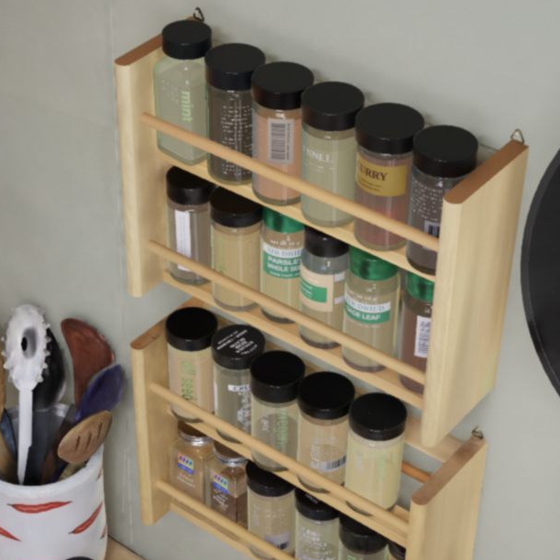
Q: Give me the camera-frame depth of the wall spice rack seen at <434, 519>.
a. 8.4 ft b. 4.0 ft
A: b
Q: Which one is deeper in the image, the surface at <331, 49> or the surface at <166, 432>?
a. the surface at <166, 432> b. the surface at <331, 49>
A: a
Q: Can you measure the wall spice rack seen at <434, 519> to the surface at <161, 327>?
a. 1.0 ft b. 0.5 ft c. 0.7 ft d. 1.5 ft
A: a
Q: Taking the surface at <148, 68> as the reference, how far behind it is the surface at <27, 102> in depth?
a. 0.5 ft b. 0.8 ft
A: b
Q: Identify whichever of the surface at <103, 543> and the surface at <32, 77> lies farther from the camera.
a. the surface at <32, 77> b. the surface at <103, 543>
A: b
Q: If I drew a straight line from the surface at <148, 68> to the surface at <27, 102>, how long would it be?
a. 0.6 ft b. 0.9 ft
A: b
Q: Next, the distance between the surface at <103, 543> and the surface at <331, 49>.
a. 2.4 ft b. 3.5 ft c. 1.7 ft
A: a
